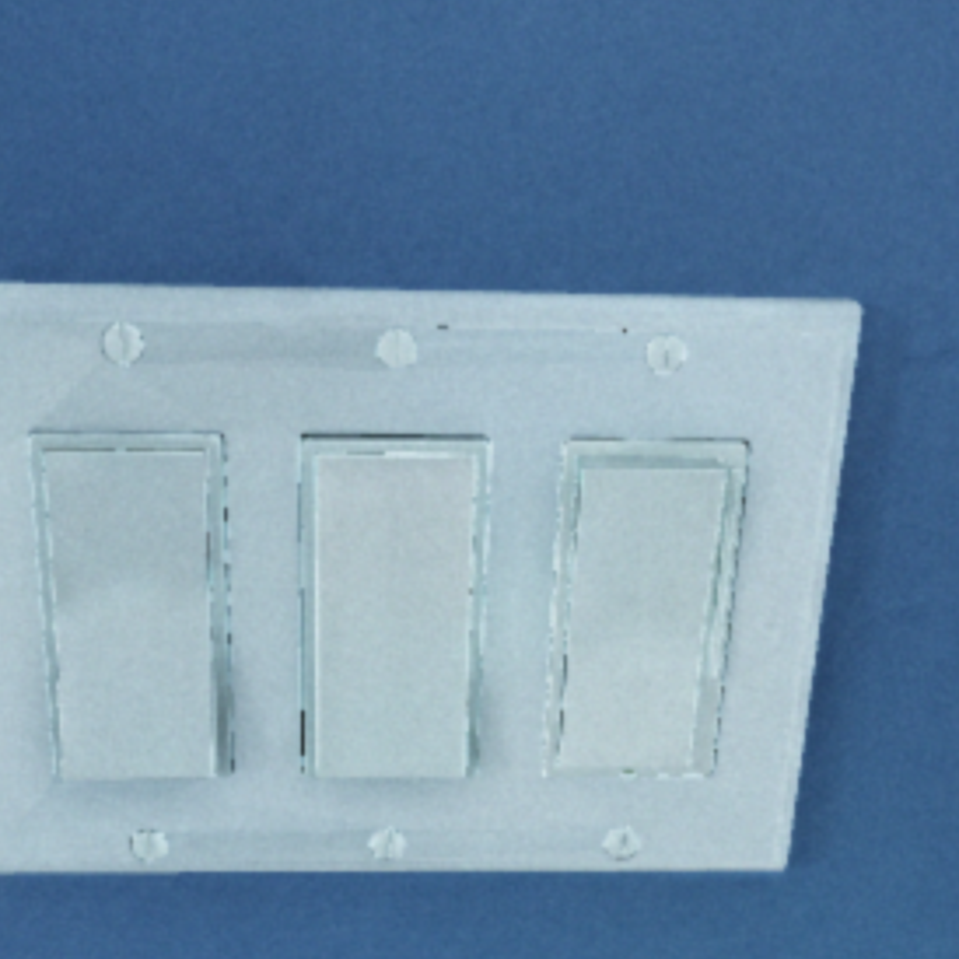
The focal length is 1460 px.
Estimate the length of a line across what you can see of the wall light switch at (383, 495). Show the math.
Physical size ≈ 11.1 cm
Endpoints: (376, 871), (387, 290)
Size in pixels = √((387 - 376)² + (871 - 290)²) = 581 px
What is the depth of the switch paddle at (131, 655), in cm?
27.3
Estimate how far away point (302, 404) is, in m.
0.250
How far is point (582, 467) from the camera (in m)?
0.252
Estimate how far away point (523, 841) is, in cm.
28.5
